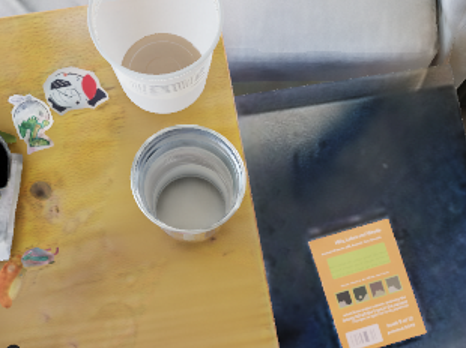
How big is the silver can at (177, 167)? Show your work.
Physical size ~ 9.8 cm
Edge pixels: (148, 139), (228, 218)
Size in the image = sqrt((228 - 148)**2 + (218 - 139)**2) = 112 px
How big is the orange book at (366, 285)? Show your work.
Physical size ~ 19.1 cm
Edge pixels: (348, 229), (385, 344)
Size in the image = sqrt((385 - 348)**2 + (344 - 229)**2) = 121 px
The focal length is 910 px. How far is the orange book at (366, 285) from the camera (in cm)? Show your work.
Depth = focal length * physical size / size in the image = 910 * 19.1 / 121 = 143.6 cm
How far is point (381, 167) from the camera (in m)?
1.479
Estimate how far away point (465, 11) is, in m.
1.503
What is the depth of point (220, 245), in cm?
90.1
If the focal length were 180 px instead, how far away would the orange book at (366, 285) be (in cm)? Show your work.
Depth = focal length * physical size / size in the image = 180 * 19.1 / 121 = 28.4 cm
